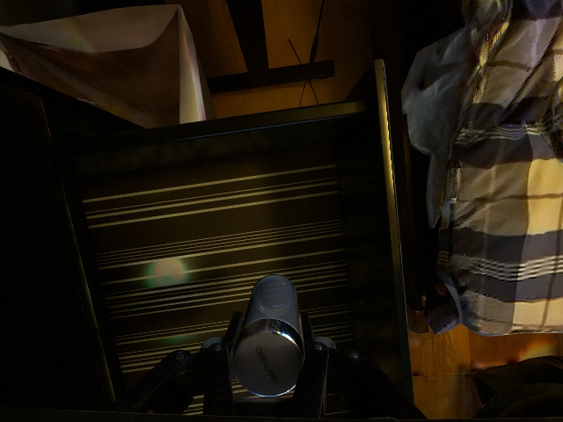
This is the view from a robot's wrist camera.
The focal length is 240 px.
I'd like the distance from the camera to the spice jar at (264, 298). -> 18.3 centimetres
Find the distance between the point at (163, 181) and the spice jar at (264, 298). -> 25.8 centimetres
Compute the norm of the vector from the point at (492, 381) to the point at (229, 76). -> 180.2 centimetres
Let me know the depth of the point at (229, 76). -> 101.0 centimetres
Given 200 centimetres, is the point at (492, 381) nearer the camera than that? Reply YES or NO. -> YES
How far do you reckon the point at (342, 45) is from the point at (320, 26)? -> 12.4 centimetres
